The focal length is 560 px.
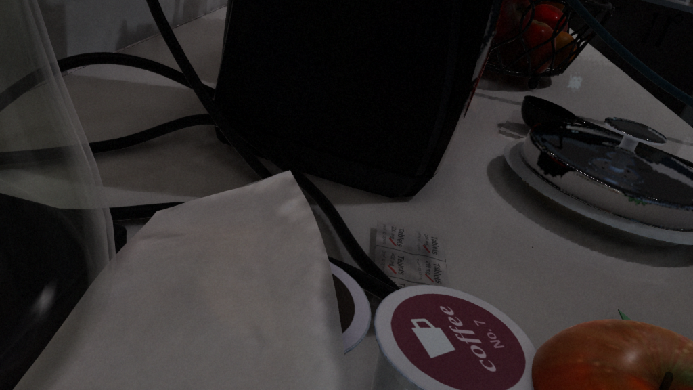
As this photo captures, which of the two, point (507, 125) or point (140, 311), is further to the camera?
point (507, 125)

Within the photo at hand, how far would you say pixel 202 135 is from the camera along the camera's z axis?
35.4cm

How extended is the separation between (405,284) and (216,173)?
5.08 inches

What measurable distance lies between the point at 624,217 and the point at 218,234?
0.263 meters

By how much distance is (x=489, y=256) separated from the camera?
0.300 m

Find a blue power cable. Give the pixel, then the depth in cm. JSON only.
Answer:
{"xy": [651, 76], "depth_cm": 57.5}

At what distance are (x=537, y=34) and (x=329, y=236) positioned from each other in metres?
0.458

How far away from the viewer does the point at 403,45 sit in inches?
11.45

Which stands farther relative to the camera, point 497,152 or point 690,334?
point 497,152

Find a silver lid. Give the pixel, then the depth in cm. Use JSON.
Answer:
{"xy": [593, 156], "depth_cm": 36.7}

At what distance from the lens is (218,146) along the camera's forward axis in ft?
1.129

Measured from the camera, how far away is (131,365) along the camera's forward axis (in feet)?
0.437

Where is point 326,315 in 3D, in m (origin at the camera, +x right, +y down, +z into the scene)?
(-0.005, 0.031, 0.142)

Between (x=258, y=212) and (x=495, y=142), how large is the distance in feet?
1.043

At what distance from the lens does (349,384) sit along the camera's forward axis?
0.200 m

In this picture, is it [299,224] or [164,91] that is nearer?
[299,224]

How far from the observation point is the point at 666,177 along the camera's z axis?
0.363 m

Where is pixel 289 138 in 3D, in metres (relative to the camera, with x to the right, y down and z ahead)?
(-0.034, -0.034, 0.334)

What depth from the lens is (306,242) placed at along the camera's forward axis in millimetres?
167
